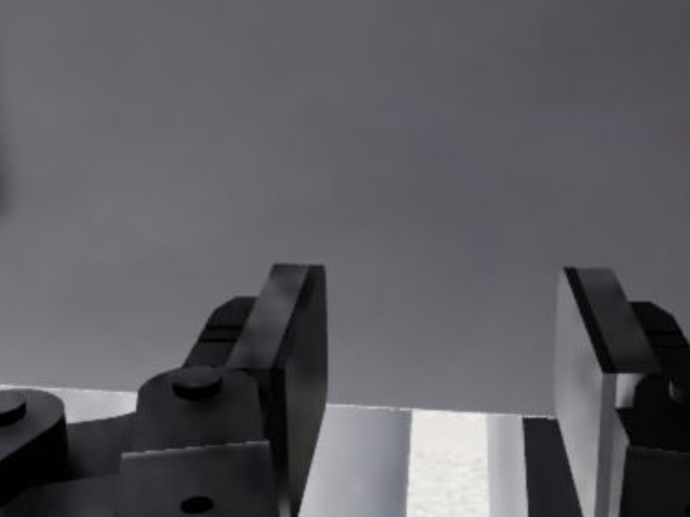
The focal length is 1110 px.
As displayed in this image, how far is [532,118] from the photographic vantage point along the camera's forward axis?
0.27 meters

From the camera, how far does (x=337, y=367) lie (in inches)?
13.74

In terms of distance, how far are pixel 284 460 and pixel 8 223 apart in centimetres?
20.5

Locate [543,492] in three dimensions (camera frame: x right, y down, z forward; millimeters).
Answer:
(95, 111, 530)

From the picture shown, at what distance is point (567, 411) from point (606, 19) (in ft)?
0.42

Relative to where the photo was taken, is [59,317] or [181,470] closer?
[181,470]

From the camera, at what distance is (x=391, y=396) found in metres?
0.36

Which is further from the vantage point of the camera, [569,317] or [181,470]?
[569,317]

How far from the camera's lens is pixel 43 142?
0.939ft

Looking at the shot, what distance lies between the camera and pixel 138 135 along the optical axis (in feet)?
0.93

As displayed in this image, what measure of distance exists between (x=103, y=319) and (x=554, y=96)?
15.4 cm

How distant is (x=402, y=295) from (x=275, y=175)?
0.187ft

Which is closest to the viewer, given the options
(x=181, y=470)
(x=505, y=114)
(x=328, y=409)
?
(x=181, y=470)

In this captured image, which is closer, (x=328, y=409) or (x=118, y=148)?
(x=118, y=148)

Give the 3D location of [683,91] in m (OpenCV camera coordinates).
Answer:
(0.081, -0.040, 0.260)

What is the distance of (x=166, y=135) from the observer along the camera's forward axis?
282 mm

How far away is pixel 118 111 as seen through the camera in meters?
0.28

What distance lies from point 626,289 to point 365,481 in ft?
1.06

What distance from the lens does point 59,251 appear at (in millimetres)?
317

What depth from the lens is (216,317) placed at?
0.480ft

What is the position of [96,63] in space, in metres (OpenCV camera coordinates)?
(-0.059, -0.046, 0.266)

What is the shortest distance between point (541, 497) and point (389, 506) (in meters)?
0.11

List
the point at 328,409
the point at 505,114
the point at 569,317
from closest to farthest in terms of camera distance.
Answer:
the point at 569,317, the point at 505,114, the point at 328,409
